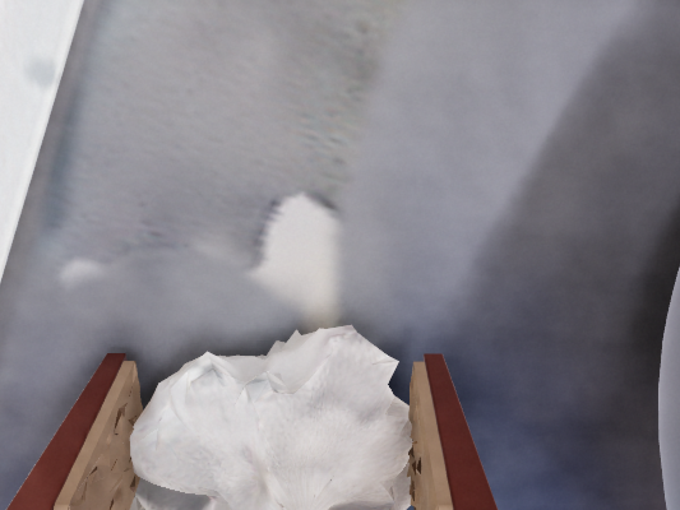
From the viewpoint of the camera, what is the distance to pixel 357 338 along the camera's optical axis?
13.4 cm

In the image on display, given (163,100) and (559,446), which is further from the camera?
(559,446)

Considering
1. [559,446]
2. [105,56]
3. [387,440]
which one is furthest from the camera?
[559,446]

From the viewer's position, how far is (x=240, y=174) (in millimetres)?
130

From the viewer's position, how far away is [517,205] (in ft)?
0.474

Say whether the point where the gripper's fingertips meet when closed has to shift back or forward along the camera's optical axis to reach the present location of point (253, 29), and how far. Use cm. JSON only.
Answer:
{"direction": "back", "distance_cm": 2.7}

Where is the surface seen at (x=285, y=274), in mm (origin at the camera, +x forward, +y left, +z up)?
(143, 10, -4)

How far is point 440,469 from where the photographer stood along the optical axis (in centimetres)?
11.2

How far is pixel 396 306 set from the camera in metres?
0.153

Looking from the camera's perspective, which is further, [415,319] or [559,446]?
[559,446]

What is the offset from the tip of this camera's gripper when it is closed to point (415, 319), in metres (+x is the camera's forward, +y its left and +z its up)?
(0.012, -0.027, 0.016)

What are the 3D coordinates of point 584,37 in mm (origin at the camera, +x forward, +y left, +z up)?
(128, -41, 36)

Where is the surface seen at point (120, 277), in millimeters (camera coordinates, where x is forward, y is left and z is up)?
(136, 39, -4)

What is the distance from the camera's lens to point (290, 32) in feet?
0.389

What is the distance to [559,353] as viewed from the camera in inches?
6.65

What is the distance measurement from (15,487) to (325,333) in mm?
76

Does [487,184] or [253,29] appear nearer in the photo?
[253,29]

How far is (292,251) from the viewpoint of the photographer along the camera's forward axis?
141mm

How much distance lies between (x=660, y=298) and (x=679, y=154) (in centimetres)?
3.5

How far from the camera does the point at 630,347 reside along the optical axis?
0.563 ft

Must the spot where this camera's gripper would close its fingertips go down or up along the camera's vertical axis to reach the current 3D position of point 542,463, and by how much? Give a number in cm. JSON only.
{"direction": "down", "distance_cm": 2.2}

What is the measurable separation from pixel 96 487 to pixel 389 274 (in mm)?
64

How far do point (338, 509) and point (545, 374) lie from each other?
6.0 centimetres

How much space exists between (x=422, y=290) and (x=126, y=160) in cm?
6.2

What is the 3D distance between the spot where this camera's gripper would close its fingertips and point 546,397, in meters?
0.068

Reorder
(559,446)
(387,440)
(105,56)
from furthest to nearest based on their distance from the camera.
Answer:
(559,446), (387,440), (105,56)

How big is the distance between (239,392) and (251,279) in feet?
0.075
